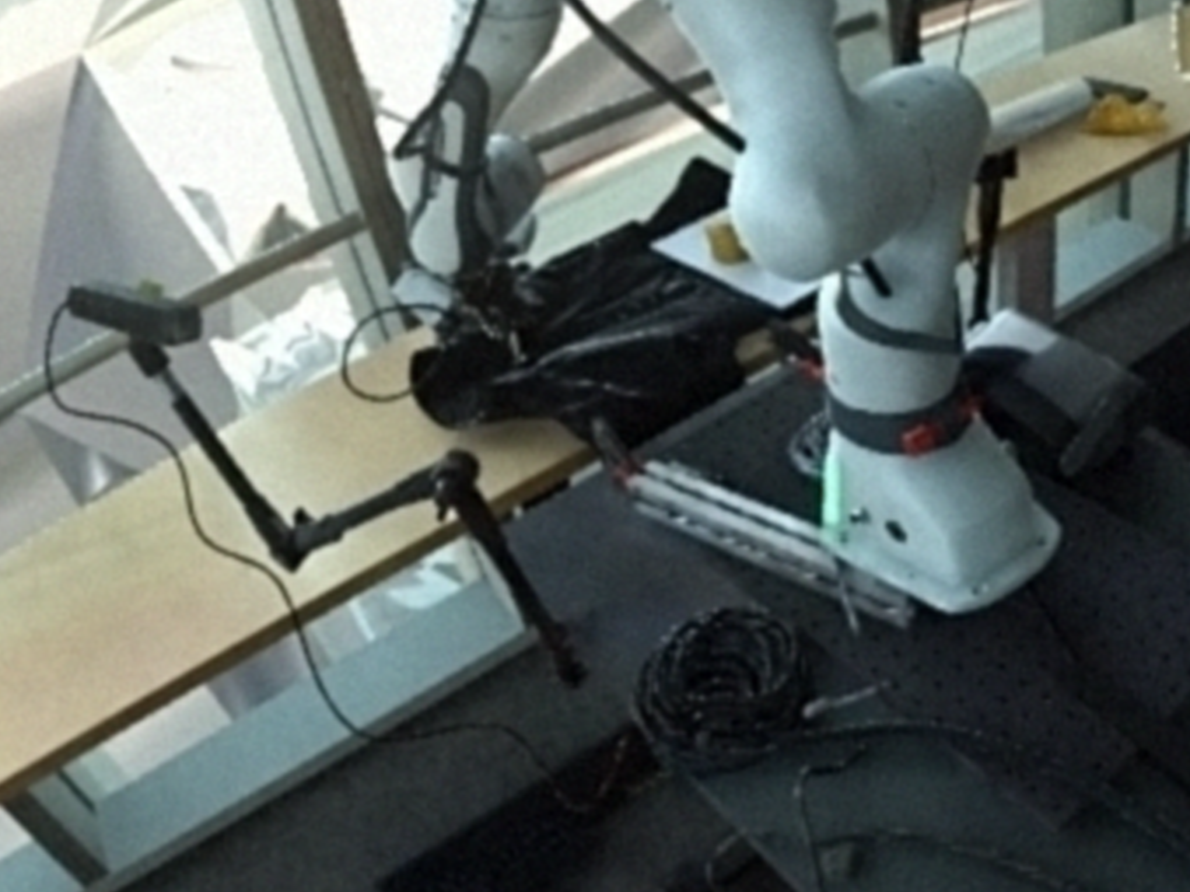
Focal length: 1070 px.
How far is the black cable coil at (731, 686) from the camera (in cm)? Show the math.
Physical span ≈ 15.4 cm
Edges: (644, 730), (804, 650)
Span in pixels = √((804 − 644)² + (730 − 650)²) = 179 px
Depth = focal length × physical span ÷ span in pixels = 1070 × 15.4 ÷ 179 = 92.1 cm
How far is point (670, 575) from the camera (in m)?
1.038
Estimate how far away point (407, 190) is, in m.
1.116
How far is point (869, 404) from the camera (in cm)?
85.0
